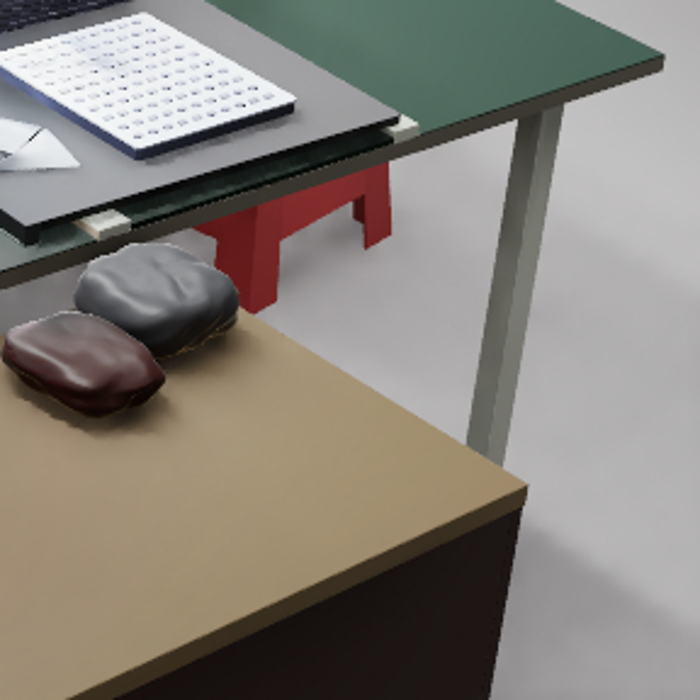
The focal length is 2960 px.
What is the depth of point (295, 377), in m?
3.08
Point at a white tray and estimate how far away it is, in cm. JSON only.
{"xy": [25, 74], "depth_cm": 339.2}
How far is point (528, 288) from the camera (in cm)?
376.4
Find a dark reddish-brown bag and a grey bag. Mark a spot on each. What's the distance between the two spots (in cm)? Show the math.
Dark reddish-brown bag: pixel (83, 373), depth ≈ 296.3 cm
Grey bag: pixel (185, 288), depth ≈ 308.6 cm
Gap across the image ≈ 13.8 cm
Depth gap = 308.6 - 296.3 = 12.3 cm
Total distance = √(gap across the image² + depth gap²) = √(13.8² + 12.3²) = 18.5 cm
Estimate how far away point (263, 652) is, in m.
2.75
